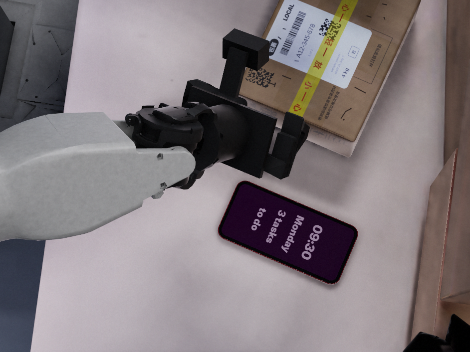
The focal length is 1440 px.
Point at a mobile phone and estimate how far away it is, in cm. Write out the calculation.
Pixel: (306, 249)
Edges: (227, 206), (348, 258)
Apparent size = sqrt((348 - 227)^2 + (258 - 206)^2) = 132 px
Real size: about 15.7 cm
Distance = focal length * real size / apparent size = 1440 * 15.7 / 132 = 171.3 cm
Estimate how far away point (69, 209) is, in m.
1.31
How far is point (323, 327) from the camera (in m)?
1.70
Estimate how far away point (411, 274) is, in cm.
170.5
